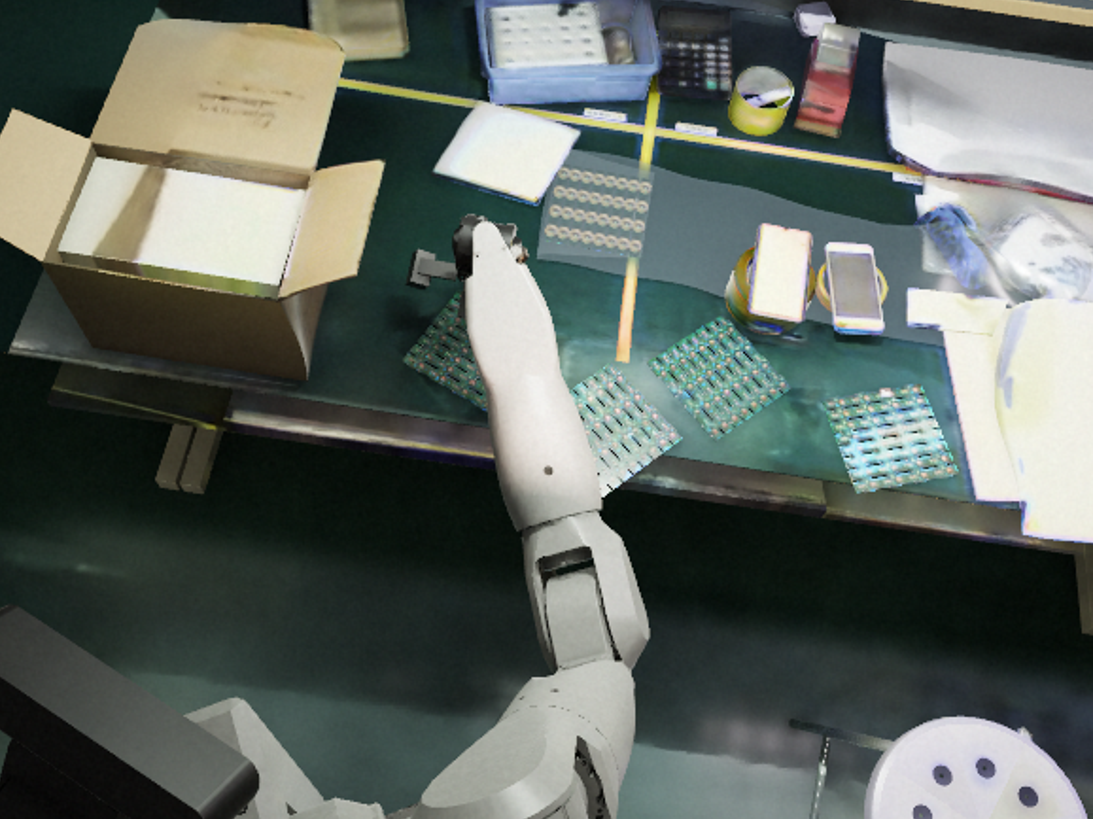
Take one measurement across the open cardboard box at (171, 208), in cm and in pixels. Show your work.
True span: about 42.7 cm
Edge pixels: (148, 357), (201, 21)
Span in the image = sqrt((201 - 148)^2 + (357 - 21)^2) = 340 px
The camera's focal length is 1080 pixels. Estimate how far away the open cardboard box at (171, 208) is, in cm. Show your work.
Depth = focal length * true span / span in the image = 1080 * 42.7 / 340 = 135.6 cm
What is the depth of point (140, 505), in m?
2.10
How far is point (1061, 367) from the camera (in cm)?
140.7
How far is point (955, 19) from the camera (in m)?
1.73
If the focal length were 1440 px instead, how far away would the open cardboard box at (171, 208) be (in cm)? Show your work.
Depth = focal length * true span / span in the image = 1440 * 42.7 / 340 = 180.8 cm
